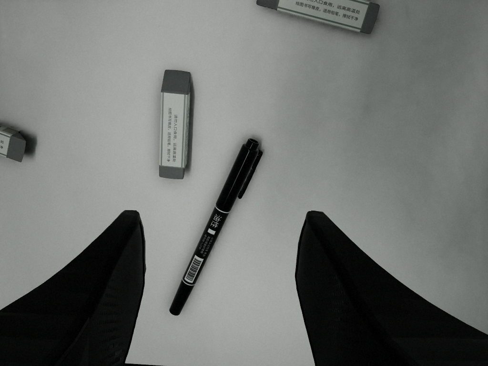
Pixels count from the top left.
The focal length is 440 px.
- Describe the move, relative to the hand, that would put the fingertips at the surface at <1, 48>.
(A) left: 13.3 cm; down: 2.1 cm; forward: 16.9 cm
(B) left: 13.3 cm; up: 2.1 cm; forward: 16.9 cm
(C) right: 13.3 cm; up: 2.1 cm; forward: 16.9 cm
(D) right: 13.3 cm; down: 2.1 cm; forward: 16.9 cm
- (B) left: 13.3 cm; up: 2.1 cm; forward: 16.9 cm
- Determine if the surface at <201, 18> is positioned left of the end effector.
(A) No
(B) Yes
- (B) Yes
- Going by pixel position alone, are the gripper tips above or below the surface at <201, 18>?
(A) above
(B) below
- (B) below
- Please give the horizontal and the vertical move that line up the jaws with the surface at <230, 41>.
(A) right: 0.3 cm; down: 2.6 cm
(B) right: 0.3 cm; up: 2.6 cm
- (B) right: 0.3 cm; up: 2.6 cm
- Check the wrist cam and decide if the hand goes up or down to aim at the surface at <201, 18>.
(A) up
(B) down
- (A) up
